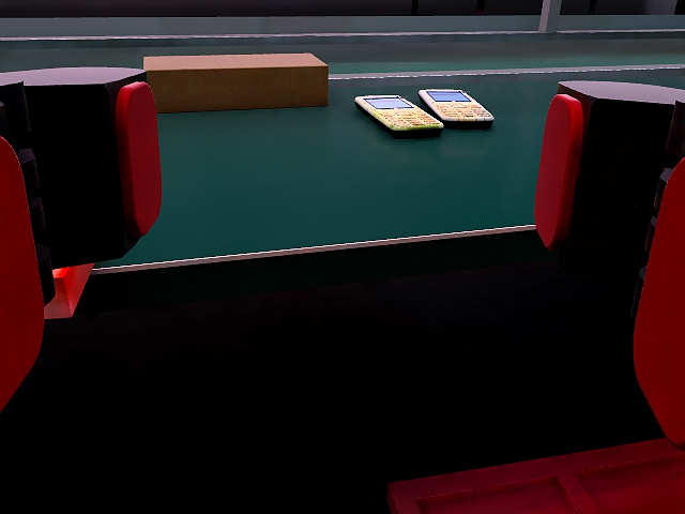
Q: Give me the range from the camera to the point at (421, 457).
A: 125.6 cm
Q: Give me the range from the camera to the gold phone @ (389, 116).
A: 60.0 cm
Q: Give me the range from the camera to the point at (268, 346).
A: 159.5 cm
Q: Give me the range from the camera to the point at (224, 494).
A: 116.2 cm
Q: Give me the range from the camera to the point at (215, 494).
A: 116.1 cm
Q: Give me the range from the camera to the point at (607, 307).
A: 180.7 cm
